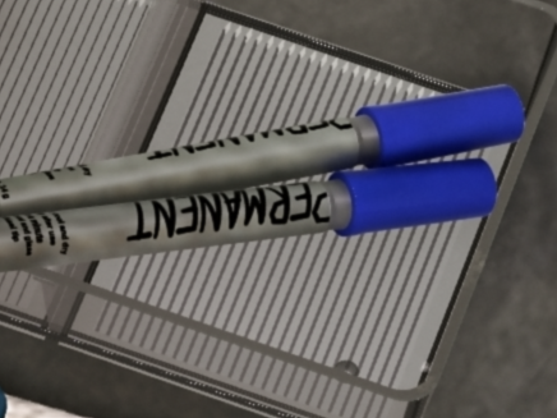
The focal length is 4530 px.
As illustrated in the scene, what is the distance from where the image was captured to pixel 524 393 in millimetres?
1256

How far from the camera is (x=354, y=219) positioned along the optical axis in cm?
124.3

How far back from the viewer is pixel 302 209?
1.236 m

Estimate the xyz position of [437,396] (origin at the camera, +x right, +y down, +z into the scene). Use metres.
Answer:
(0.044, 0.052, 1.255)

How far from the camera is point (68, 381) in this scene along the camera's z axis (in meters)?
1.255

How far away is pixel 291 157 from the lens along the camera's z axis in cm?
124.3

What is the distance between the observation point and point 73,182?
3.985 ft

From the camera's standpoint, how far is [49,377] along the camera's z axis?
4.118ft

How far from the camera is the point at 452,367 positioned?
4.132ft

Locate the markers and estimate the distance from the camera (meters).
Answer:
(128, 224), 1.211 meters
